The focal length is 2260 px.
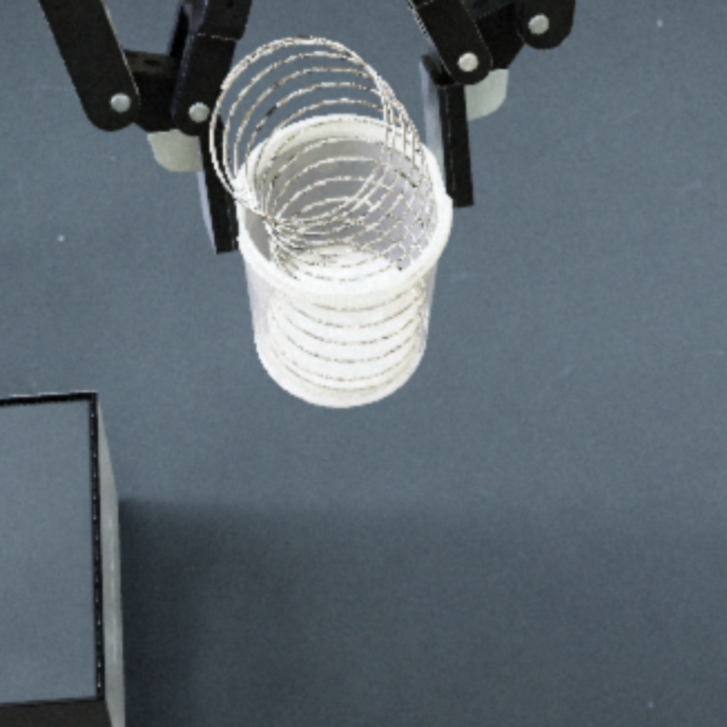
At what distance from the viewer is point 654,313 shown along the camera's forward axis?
2.549 feet

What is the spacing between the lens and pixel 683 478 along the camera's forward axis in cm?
74.6

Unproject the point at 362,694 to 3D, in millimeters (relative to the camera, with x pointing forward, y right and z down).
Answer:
(708, -1, 103)

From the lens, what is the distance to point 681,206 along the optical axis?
799 millimetres

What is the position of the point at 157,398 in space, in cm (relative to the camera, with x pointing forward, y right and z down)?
(75.9, -6.9, 1.2)

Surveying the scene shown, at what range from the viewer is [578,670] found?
71.2 cm

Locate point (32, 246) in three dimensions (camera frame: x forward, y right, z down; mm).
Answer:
(790, -117, -41)

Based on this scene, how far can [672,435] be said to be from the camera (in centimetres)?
75.3

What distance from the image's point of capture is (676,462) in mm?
748

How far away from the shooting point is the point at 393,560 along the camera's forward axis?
730mm

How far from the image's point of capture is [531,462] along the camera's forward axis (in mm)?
748

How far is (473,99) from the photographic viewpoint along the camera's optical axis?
0.565 m

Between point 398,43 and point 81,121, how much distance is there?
0.121 meters
